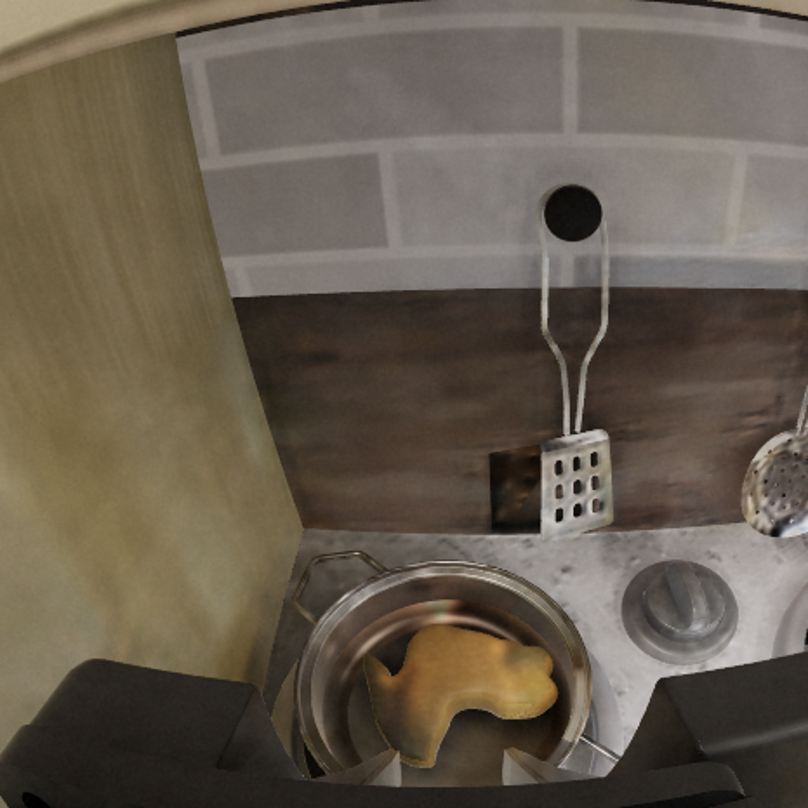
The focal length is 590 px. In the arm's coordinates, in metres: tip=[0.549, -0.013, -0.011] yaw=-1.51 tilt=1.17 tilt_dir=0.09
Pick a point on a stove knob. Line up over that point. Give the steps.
Stove knob: pixel (680, 589)
Going straight down, the gripper lands at: (459, 798)
Offset right in the image ≈ 0.094 m
Offset up in the image ≈ 0.079 m
Image right, in the arm's axes = (cos(yaw), sin(yaw)) = (cos(-1.51), sin(-1.51)) = (0.061, -0.998)
Image up, in the arm's axes = (-sin(yaw), cos(yaw)) = (0.998, 0.061)
Move = offset right × image right + offset up × image up = 0.094 × (0.061, -0.998) + 0.079 × (0.998, 0.061) = (0.085, -0.089) m
Goal = tip + move = (0.549, -0.013) + (0.085, -0.089) = (0.634, -0.102) m
Length of the move = √(0.085² + (-0.089)²) = 0.123 m
Lined up to begin with (within 0.02 m)? 0.123 ≥ 0.02, so no
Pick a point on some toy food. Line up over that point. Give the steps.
Toy food: pixel (430, 702)
Going straight down, the gripper lands at: (459, 798)
Offset right in the image ≈ -0.009 m
Offset up in the image ≈ 0.031 m
Image right, in the arm's axes = (cos(yaw), sin(yaw)) = (cos(-1.51), sin(-1.51)) = (0.061, -0.998)
Image up, in the arm's axes = (-sin(yaw), cos(yaw)) = (0.998, 0.061)
Move = offset right × image right + offset up × image up = -0.009 × (0.061, -0.998) + 0.031 × (0.998, 0.061) = (0.030, 0.011) m
Goal = tip + move = (0.549, -0.013) + (0.030, 0.011) = (0.579, -0.002) m
Length of the move = √(0.030² + 0.011²) = 0.032 m
Lined up to begin with (within 0.02 m)? 0.032 ≥ 0.02, so no
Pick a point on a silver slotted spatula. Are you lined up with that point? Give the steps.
Silver slotted spatula: pixel (548, 523)
Going straight down, the gripper lands at: (459, 798)
Offset right in the image ≈ 0.038 m
Offset up in the image ≈ 0.105 m
Image right, in the arm's axes = (cos(yaw), sin(yaw)) = (cos(-1.51), sin(-1.51)) = (0.061, -0.998)
Image up, in the arm's axes = (-sin(yaw), cos(yaw)) = (0.998, 0.061)
Move = offset right × image right + offset up × image up = 0.038 × (0.061, -0.998) + 0.105 × (0.998, 0.061) = (0.107, -0.032) m
Goal = tip + move = (0.549, -0.013) + (0.107, -0.032) = (0.656, -0.045) m
Length of the move = √(0.107² + (-0.032)²) = 0.112 m
Lined up (within 0.02 m)? 0.112 ≥ 0.02, so no
